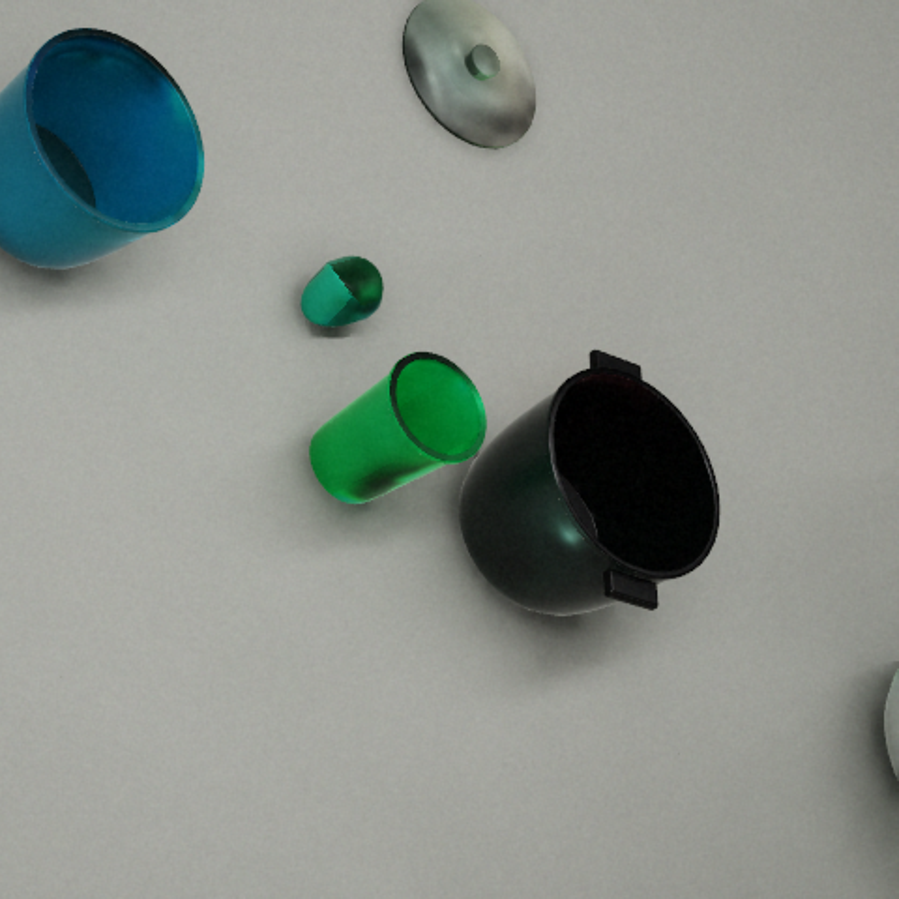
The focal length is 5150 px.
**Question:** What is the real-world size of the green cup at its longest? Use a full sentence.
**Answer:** The real-world length of the green cup comes to approximately 0.09 meters.

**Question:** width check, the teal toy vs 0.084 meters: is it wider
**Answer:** No

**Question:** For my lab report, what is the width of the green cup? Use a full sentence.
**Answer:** The real-world width of the green cup is close to 0.05 meters.

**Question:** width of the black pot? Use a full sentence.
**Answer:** From the image, the width of the black pot is estimated at 0.14 meters.

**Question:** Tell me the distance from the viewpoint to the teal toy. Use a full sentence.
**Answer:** The camera sees the teal toy at a depth of 2.63 meters.

